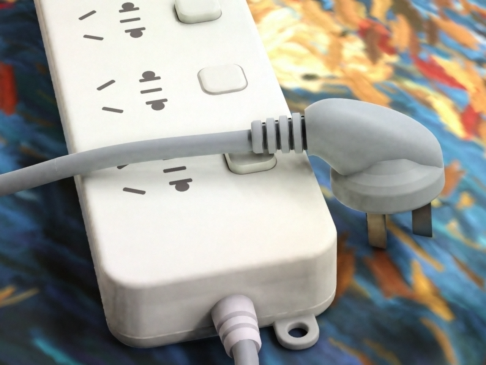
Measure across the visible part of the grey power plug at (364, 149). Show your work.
Physical size ≈ 3.3 cm
Edges: (331, 191), (396, 111)
Size in the image = √((396 - 331)² + (191 - 111)²) = 103 px
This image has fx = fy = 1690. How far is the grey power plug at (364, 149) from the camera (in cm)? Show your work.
Depth = focal length × physical size / size in the image = 1690 × 3.3 / 103 = 54.1 cm
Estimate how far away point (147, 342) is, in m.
0.513
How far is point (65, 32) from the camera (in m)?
0.594
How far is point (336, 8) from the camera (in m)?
0.649
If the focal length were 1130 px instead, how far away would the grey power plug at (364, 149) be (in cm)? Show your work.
Depth = focal length × physical size / size in the image = 1130 × 3.3 / 103 = 36.2 cm
